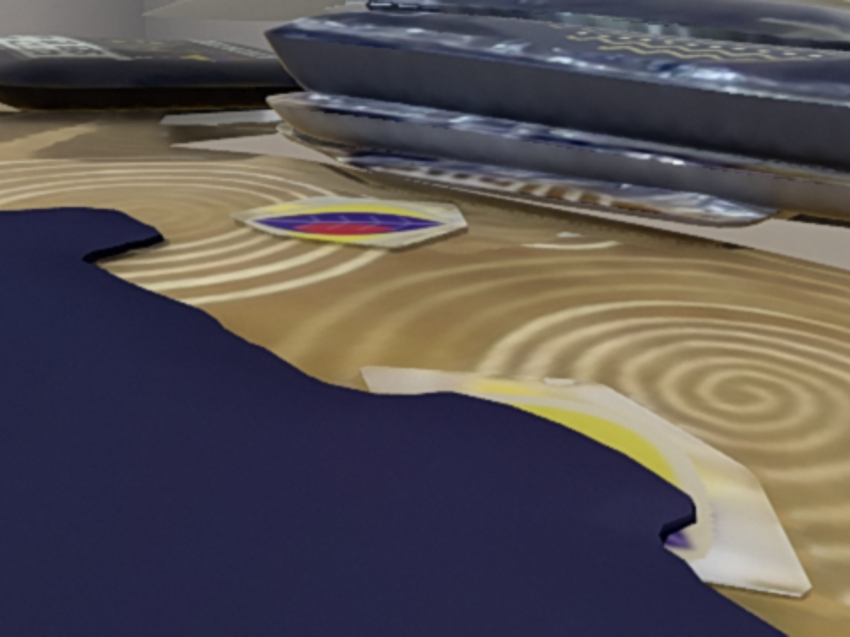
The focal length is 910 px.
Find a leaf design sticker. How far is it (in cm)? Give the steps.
Pixel: (285, 218)
Opposite edges: (228, 214), (465, 228)
Size in the image = √((465 - 228)² + (228 - 214)²) = 237 px
True size ≈ 7.1 cm
Depth = focal length · true size / size in the image = 910 · 7.1 / 237 = 27.3 cm
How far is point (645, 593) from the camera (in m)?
0.108
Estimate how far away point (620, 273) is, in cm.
25.6
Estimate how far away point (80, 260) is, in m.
0.217
